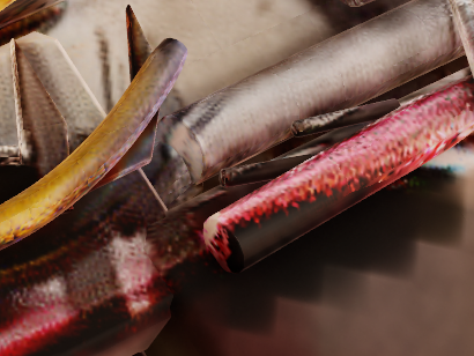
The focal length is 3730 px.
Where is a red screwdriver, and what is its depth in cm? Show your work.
Position in the image: (405, 150)
Edges: (330, 145), (362, 199)
Size in pixels = √((362 - 330)² + (199 - 145)²) = 63 px
Real size ≈ 1.3 cm
Depth = focal length · real size / size in pixels = 3730 · 1.3 / 63 = 77.0 cm
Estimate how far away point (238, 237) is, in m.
0.77
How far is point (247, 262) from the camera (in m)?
0.77
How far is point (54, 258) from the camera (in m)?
0.77
